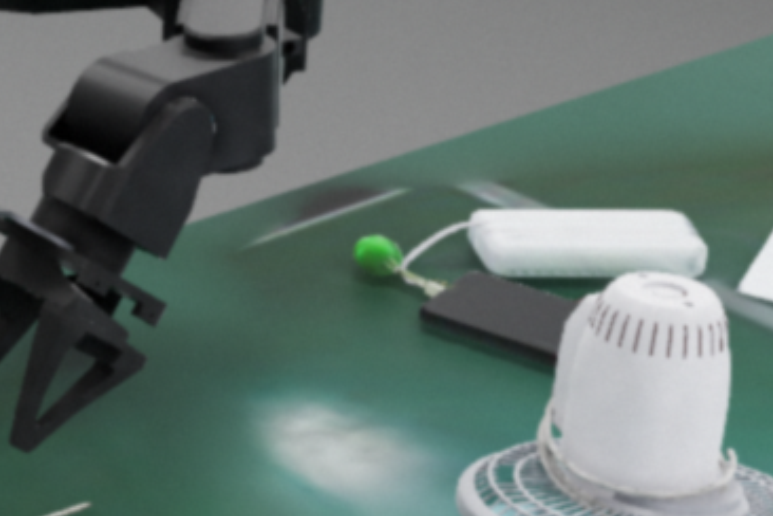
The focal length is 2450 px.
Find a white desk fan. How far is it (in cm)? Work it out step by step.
Position in the image: (636, 434)
Endpoints: (632, 488), (650, 273)
Size in pixels = √((650 − 632)² + (488 − 273)²) = 216 px
True size ≈ 11.9 cm
Depth = focal length × true size / size in pixels = 2450 × 11.9 / 216 = 135.0 cm
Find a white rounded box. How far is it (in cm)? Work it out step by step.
Position in the image: (592, 252)
Endpoints: (471, 243), (704, 243)
Size in pixels = 704 − 471 = 233 px
True size ≈ 16.2 cm
Depth = focal length × true size / size in pixels = 2450 × 16.2 / 233 = 170.3 cm
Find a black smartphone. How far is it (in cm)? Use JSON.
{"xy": [531, 309], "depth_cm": 162.2}
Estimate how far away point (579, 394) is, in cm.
133.7
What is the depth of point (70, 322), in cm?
122.2
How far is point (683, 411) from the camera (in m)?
1.311
